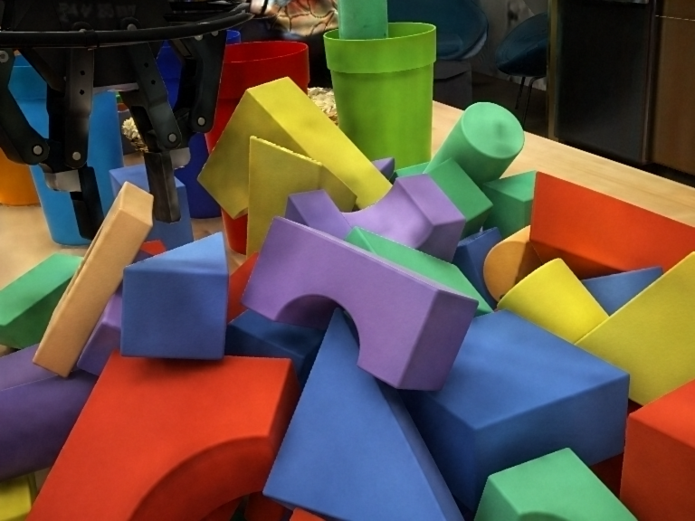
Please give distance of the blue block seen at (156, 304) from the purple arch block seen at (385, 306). Going straight from the blue block seen at (156, 304) to the purple arch block seen at (385, 306) covers 84 mm.
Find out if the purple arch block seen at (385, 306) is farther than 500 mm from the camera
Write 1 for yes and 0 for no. 0
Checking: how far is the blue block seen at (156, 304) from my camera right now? Measured from the camera, the blue block seen at (156, 304) is 310 mm away.
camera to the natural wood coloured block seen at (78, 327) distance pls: From the lens, the natural wood coloured block seen at (78, 327) is about 349 mm away.
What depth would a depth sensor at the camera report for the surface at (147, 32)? Judging by eye, the surface at (147, 32) is 332 mm from the camera.
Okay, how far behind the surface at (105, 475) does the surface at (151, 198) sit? Relative to the camera, the surface at (151, 198) is deeper than the surface at (105, 475) by 110 mm.
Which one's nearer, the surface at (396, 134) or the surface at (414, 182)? Looking at the surface at (396, 134) and the surface at (414, 182), what sits nearer the lens is the surface at (414, 182).
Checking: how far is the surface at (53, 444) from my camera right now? The distance from the camera to the surface at (53, 444) comes out to 341 mm.
